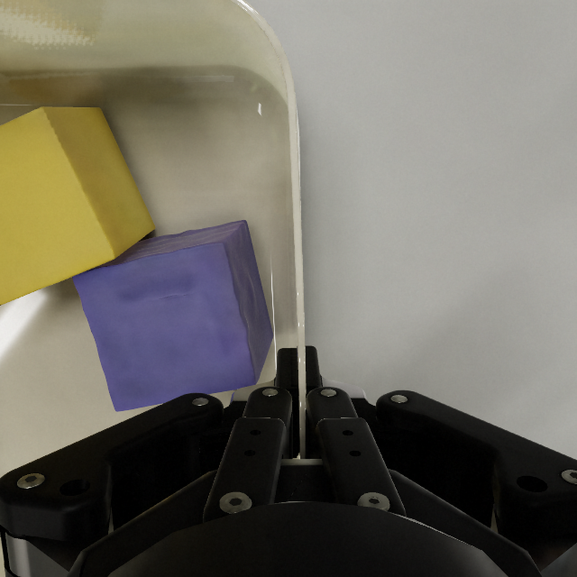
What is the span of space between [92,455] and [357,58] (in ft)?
0.71

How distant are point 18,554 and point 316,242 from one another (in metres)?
0.21

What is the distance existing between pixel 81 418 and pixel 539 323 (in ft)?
0.79

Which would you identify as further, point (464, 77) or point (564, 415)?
point (564, 415)

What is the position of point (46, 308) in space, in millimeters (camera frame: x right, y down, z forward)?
(-120, 10, 308)

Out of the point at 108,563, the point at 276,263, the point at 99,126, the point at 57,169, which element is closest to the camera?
the point at 108,563

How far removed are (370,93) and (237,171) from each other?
71 millimetres

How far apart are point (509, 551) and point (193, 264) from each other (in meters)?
0.16

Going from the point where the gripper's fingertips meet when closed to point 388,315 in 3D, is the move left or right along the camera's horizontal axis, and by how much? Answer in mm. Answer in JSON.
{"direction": "right", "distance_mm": 48}

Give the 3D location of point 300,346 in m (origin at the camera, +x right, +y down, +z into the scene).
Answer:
(0.003, 0.016, 0.166)

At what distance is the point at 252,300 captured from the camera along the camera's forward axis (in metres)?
0.27

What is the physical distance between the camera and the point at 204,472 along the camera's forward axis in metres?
0.16

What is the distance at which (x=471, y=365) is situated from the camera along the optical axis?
322 millimetres

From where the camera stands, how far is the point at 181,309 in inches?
9.49

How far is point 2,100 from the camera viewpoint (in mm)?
283

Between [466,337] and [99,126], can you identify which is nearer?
[99,126]

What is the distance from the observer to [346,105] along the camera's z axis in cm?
28.9

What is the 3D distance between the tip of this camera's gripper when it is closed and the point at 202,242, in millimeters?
69

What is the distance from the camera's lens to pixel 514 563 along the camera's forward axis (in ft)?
0.35

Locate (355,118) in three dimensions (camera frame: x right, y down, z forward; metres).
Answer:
(0.031, -0.080, 0.291)

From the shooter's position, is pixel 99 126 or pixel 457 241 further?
pixel 457 241

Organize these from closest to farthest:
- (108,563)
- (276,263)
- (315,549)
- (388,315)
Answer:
(315,549) → (108,563) → (276,263) → (388,315)

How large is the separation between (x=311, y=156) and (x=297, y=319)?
5.93 inches

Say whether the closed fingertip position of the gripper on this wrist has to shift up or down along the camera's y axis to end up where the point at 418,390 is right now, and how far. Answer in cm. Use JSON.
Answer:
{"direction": "down", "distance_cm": 2.4}

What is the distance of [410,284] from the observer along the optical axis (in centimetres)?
31.2

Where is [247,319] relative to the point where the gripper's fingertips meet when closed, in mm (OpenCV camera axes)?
(-19, -18, 36)

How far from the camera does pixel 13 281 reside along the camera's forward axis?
0.24 m
